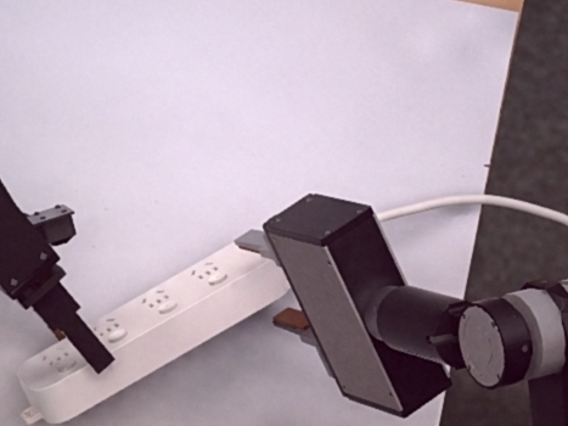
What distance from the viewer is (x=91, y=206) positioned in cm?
208.5

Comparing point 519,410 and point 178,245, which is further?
point 519,410

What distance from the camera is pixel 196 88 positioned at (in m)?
2.126

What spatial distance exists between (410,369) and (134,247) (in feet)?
0.983

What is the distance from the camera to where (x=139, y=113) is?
2117 millimetres

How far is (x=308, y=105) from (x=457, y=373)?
664 millimetres

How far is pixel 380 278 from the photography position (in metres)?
1.840

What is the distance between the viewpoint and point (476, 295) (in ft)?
9.044

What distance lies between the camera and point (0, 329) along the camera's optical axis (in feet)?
6.704

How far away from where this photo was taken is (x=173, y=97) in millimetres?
2123

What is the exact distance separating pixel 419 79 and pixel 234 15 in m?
0.152

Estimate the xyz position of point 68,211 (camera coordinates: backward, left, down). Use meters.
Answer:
(-1.958, 0.152, -0.001)

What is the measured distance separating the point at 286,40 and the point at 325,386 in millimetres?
285

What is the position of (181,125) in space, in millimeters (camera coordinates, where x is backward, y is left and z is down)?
(-2113, 78, -66)

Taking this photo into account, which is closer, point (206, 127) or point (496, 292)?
point (206, 127)

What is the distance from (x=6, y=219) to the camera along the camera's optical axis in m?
1.878

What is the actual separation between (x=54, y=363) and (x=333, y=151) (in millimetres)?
281

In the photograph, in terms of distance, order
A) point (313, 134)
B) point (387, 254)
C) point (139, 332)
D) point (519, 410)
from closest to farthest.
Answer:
point (387, 254) → point (139, 332) → point (313, 134) → point (519, 410)

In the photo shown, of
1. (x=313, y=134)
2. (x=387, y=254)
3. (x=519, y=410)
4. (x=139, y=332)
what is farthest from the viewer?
(x=519, y=410)

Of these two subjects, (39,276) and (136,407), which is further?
(136,407)

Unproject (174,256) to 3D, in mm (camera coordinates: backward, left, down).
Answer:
(-2069, 82, 32)

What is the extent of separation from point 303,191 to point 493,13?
21.2 centimetres

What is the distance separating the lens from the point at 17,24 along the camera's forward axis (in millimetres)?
2146
